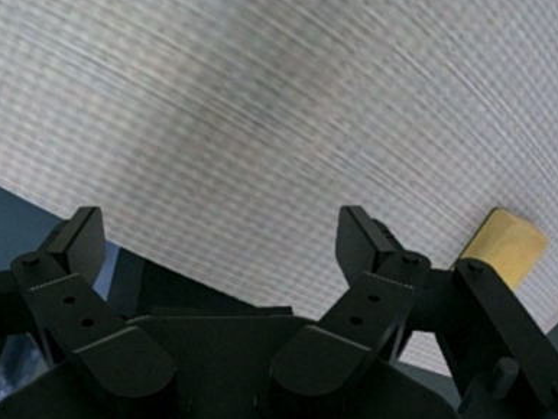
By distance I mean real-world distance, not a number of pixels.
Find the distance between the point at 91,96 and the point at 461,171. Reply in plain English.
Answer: Straight-line distance, the point at 91,96 to the point at 461,171: 27.4 centimeters.
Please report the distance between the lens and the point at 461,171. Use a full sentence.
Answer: The camera depth at the point at 461,171 is 30.8 centimeters.
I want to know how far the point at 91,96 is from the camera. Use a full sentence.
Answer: From the lens, the point at 91,96 is about 23.4 centimeters away.
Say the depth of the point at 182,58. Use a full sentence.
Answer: The distance from the camera to the point at 182,58 is 23.1 centimeters.
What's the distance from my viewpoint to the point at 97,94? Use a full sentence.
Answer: From the lens, the point at 97,94 is about 23.4 centimeters away.
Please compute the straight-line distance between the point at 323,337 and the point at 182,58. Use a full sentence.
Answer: The point at 182,58 lies at a distance from the point at 323,337 of about 20.8 centimeters.
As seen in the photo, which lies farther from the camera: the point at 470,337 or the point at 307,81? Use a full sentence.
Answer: Of the point at 470,337 and the point at 307,81, the one farther from the camera is the point at 307,81.
